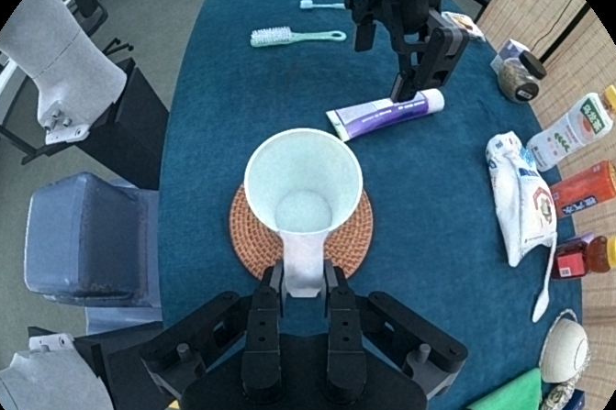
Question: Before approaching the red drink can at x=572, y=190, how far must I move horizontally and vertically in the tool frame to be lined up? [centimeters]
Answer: The alignment correction needed for the red drink can at x=572, y=190 in the tool frame is 41.3 cm to the right and 6.2 cm up.

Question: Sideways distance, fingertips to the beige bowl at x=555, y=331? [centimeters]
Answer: 40.9 cm to the right, roughly.

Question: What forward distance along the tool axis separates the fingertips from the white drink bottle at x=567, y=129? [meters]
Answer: Looks like 0.087 m.

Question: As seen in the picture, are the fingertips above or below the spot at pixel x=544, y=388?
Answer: In the picture, the fingertips are above the spot at pixel x=544, y=388.

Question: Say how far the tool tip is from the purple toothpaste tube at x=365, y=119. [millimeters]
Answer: About 211 mm straight-line.

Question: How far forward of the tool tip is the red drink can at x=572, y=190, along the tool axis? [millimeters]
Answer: The red drink can at x=572, y=190: 74 mm.

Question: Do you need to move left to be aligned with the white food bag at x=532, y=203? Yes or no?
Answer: no

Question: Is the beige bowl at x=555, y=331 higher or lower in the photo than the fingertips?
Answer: The beige bowl at x=555, y=331 is lower in the photo.

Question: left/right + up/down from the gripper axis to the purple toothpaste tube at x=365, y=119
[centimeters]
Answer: In the end effector's frame, pointing the fingers straight at the purple toothpaste tube at x=365, y=119 calls for a shift of 7.6 cm to the right and 11.7 cm up.

